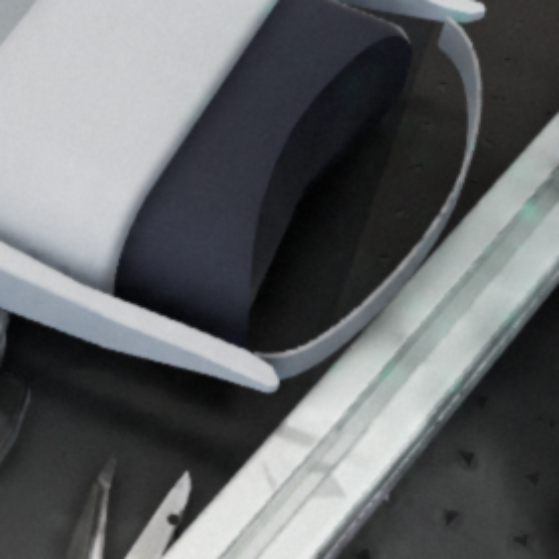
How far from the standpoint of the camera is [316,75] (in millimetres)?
495

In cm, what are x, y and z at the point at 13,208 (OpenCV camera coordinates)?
(-9.4, -2.5, 45.7)

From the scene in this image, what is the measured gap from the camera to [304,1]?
51.6cm

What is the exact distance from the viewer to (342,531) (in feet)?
1.42

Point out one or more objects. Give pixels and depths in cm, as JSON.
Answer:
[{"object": "headset", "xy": [173, 35], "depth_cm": 48.9}]

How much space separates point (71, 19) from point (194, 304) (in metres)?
0.12

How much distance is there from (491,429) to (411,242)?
0.292ft

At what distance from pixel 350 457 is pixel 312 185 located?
149 mm

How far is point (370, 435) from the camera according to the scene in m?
0.45

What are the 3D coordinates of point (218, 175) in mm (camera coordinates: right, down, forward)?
(-22, -37, 466)

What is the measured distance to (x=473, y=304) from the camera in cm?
47.9

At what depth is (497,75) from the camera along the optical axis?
599 mm

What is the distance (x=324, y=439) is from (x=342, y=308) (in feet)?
0.28

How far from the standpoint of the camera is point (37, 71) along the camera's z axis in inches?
18.71

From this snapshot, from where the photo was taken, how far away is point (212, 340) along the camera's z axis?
1.439ft
